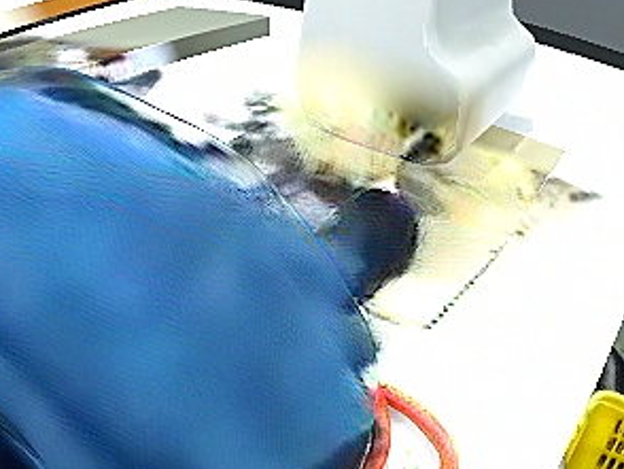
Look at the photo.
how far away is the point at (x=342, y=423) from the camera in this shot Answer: Approximately 31.2 centimetres.
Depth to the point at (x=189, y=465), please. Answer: About 25.7 centimetres.
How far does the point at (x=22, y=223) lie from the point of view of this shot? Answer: Approximately 26.8 centimetres.
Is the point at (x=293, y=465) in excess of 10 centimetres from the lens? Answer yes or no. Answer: Yes
